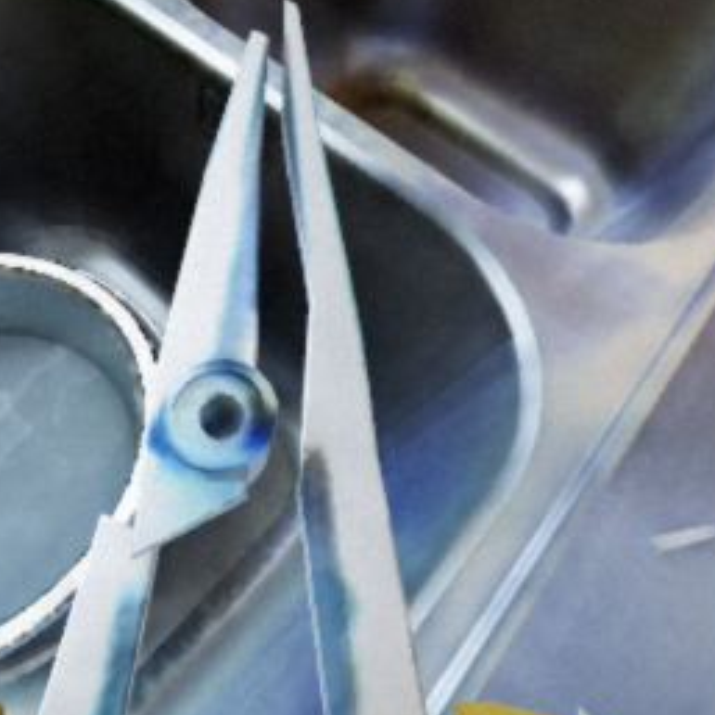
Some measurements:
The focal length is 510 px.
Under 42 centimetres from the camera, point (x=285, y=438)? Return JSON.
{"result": true}
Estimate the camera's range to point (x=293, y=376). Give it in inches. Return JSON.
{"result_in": 12.6}
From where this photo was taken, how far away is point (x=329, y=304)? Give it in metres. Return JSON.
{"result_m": 0.104}
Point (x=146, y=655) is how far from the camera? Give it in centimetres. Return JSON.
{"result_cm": 24.5}
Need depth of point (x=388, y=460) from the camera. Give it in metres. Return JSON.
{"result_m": 0.258}
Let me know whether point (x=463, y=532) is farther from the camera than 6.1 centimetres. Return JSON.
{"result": true}
